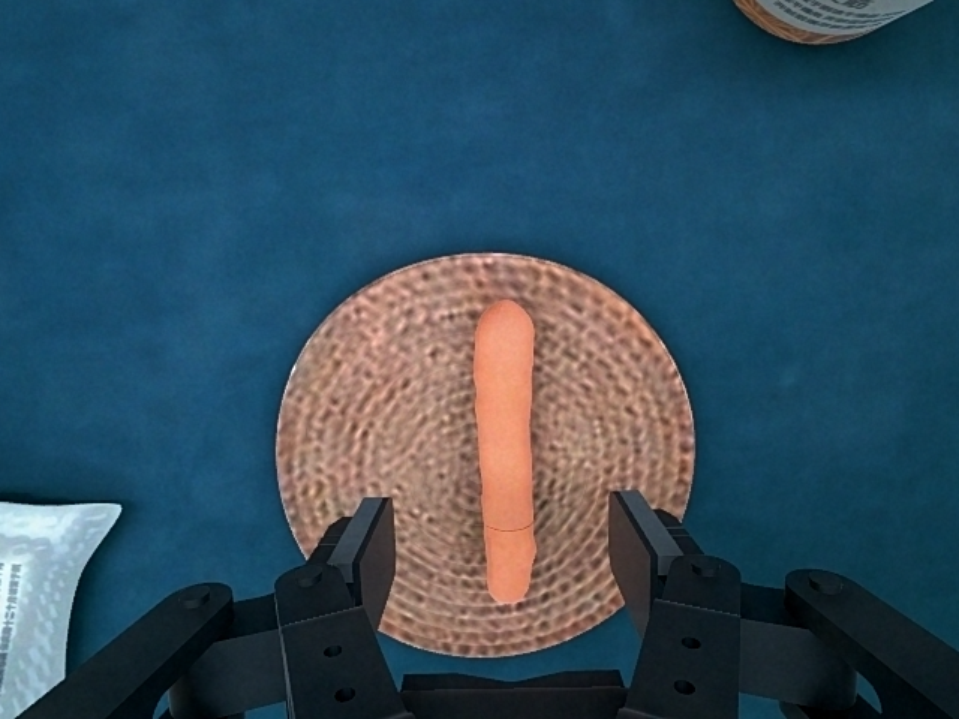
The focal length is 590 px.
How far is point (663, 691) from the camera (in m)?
0.07
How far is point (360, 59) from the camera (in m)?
0.21
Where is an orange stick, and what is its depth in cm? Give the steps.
Location: (510, 417)
Edge pixels: (502, 529), (504, 299)
Apparent size = sqrt((504 - 502)^2 + (529 - 299)^2) = 230 px
Physical size: about 8.2 cm
Depth = focal length * physical size / apparent size = 590 * 8.2 / 230 = 21.0 cm
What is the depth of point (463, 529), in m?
0.23
